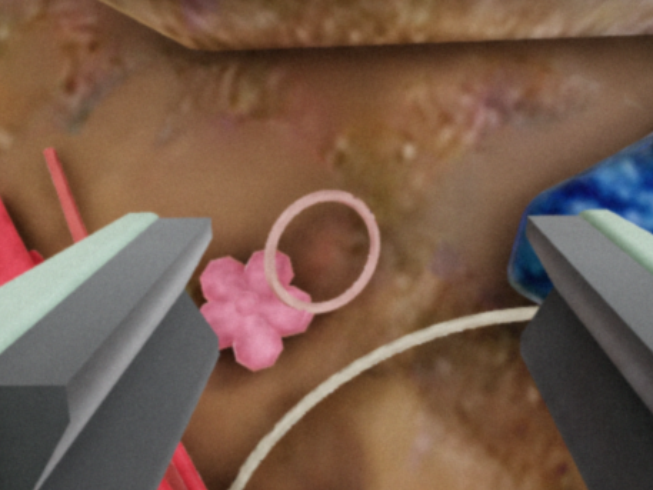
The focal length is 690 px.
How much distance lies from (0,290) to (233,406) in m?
0.104

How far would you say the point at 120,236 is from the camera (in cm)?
8.8

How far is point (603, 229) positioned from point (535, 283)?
69mm

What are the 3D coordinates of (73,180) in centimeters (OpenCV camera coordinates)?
(-6.4, -1.7, 18.1)

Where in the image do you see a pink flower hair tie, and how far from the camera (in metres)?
(256, 290), 0.160 metres

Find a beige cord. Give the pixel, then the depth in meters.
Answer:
[409,343], 0.155 meters

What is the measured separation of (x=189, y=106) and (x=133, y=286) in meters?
0.119

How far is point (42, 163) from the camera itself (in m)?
0.183

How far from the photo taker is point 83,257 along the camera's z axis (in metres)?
0.080

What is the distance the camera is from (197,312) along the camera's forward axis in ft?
0.338

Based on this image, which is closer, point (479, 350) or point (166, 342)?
point (166, 342)

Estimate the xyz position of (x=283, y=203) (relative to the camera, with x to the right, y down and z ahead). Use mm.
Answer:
(-11, -11, 176)

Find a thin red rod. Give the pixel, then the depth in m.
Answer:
(60,182), 0.177 m

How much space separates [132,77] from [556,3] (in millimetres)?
109

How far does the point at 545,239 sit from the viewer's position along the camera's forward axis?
0.287 ft

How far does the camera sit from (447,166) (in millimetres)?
175

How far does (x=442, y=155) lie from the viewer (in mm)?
176

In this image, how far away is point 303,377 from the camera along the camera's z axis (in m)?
0.168

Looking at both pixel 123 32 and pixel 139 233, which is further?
pixel 123 32
